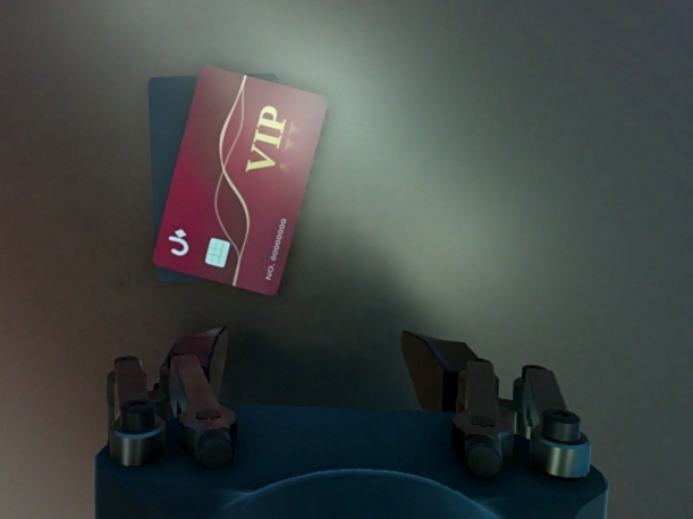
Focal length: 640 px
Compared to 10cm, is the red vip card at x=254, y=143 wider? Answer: no
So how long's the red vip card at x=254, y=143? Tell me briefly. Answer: 8.6cm.
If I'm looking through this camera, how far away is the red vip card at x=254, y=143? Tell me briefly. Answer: Depth: 26.3cm.
